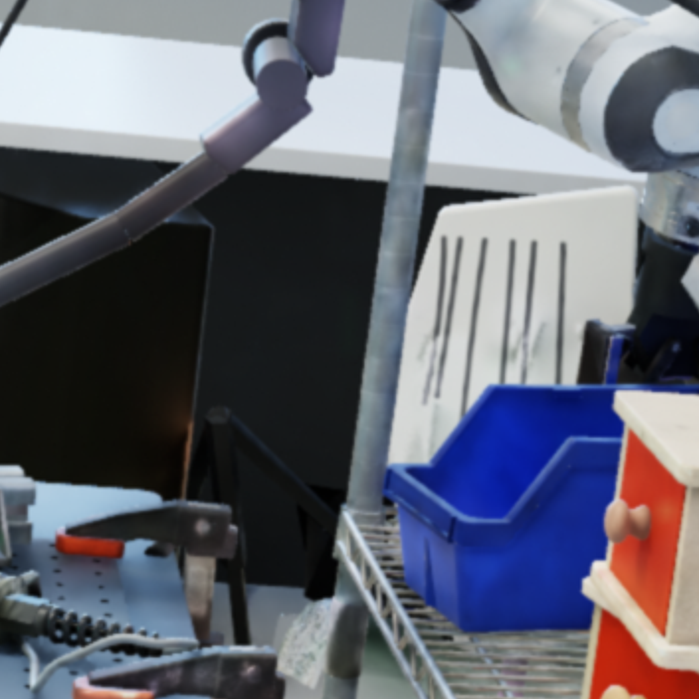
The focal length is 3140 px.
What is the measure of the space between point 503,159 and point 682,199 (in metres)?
1.518

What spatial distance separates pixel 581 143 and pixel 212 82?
188.1 cm

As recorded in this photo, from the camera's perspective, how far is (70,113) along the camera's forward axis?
3555 millimetres

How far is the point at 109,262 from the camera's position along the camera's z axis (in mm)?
3558

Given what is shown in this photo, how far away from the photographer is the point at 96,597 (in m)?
1.838

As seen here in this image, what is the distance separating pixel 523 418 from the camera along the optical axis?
2.092m

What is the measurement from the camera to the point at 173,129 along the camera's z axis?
139.29 inches

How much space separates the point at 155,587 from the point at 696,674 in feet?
1.242

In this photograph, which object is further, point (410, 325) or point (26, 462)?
point (26, 462)

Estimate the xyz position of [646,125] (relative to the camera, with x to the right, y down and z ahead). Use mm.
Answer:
(191, -144, 2019)

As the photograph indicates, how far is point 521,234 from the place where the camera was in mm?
3014

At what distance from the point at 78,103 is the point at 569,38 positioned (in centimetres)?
163.4

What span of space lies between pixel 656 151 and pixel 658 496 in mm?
411

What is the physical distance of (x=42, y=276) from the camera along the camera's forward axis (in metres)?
1.428

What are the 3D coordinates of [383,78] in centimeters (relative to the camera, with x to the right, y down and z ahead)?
(4.4, -35.6, 412.4)

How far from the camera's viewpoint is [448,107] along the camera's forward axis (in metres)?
3.946

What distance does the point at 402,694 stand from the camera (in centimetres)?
402.5

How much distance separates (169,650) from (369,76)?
2.495 meters

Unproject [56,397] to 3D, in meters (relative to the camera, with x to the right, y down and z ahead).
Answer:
(-0.335, 0.054, 3.594)
